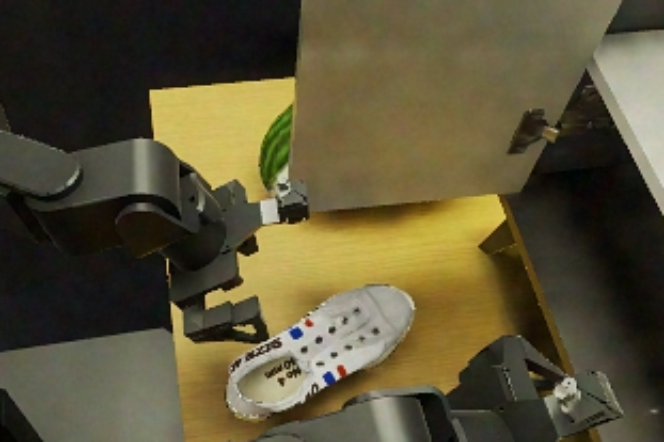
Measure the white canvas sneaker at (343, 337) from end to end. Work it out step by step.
Real size ≈ 24.2 cm
Endpoints: (224, 395), (413, 303)
Apparent size = √((413 − 224)² + (395 − 303)²) = 210 px
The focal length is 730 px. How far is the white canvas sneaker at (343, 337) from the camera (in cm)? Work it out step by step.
Distance from the camera = focal length × real size / apparent size = 730 × 24.2 / 210 = 84.1 cm
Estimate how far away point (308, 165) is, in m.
0.720
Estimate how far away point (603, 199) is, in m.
0.822
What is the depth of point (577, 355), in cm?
72.0
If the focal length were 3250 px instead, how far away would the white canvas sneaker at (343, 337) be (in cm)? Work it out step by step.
Distance from the camera = focal length × real size / apparent size = 3250 × 24.2 / 210 = 374.5 cm
